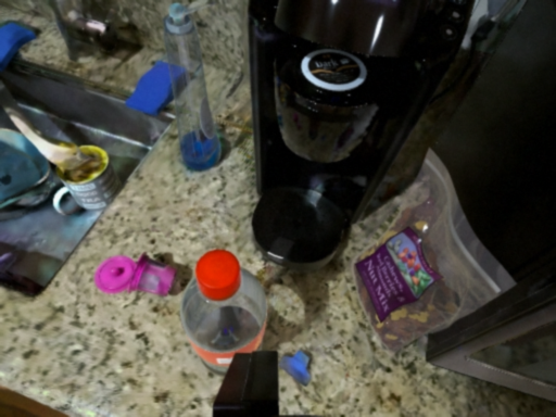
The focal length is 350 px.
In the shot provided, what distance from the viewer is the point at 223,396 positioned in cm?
6.8

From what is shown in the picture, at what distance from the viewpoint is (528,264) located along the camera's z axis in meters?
0.266

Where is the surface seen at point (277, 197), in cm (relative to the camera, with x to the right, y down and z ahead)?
(-0.1, -1.6, 49.7)

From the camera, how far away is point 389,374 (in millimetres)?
409

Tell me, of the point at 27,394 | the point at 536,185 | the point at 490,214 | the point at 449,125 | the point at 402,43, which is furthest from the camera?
the point at 449,125

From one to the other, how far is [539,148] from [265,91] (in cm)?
24.5

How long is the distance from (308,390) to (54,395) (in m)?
0.271

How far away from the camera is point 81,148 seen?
2.080 ft

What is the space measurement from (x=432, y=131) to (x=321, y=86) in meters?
0.453

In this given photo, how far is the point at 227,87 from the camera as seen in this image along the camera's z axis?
0.673 m

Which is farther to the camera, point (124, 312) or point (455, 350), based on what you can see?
point (124, 312)

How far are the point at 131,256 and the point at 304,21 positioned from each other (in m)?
0.367

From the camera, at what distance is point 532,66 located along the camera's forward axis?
33.2cm

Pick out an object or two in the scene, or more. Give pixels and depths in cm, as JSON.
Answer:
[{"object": "clear spray bottle", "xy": [202, 133], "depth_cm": 49.8}, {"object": "plastic bag", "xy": [457, 276], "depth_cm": 32.2}, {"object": "pink container", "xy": [153, 274], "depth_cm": 41.4}, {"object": "coffee pod", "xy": [330, 71], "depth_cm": 28.1}]

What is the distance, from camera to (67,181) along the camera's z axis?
0.591m

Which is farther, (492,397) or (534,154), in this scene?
(492,397)

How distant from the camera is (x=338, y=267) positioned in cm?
47.9

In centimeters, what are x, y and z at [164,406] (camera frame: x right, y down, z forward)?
(-12.0, 21.0, 37.6)
